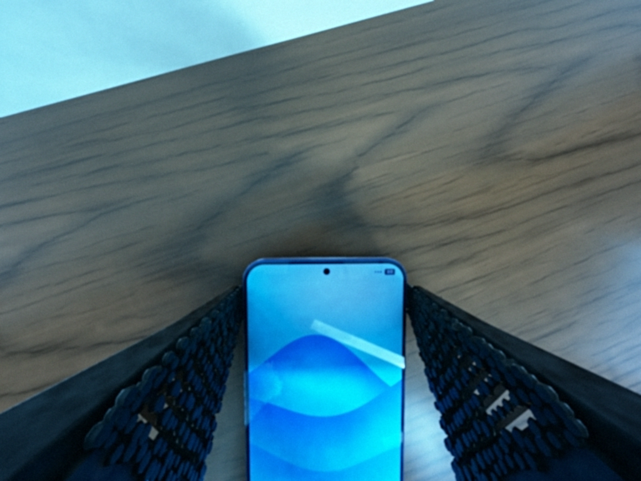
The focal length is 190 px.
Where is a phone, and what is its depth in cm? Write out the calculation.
Location: (351, 379)
Edge pixels: (244, 369), (405, 369)
Size in the image = 405 - 244 = 161 px
Real size ~ 7.5 cm
Depth = focal length * real size / size in the image = 190 * 7.5 / 161 = 8.9 cm
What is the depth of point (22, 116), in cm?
11.0
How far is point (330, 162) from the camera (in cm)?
11.7
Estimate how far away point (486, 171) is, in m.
0.122
